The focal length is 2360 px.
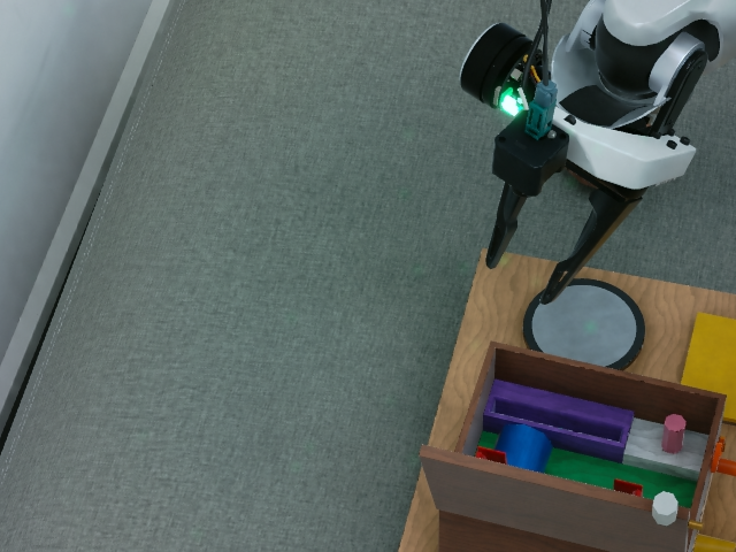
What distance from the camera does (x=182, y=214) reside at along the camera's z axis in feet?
5.220

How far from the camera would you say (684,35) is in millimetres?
1240

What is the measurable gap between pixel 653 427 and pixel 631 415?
14mm

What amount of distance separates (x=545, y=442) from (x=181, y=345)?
319 millimetres

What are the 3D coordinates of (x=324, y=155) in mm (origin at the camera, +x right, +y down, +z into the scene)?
(-29, -82, 1601)

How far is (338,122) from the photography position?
1.620 meters

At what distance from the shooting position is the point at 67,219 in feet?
6.411

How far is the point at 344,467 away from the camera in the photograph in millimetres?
1439

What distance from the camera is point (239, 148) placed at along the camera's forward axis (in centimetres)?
161.9

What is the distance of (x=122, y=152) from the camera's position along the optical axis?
1684 mm

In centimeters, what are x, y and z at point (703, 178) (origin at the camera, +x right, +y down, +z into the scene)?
(22.4, -6.5, 158.0)

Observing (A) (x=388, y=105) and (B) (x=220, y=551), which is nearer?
(B) (x=220, y=551)

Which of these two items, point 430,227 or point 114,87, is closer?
point 430,227

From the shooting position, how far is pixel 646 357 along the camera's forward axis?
1.386 meters

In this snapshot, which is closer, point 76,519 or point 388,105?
point 76,519

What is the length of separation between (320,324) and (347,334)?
20mm

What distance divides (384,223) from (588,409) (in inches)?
11.55
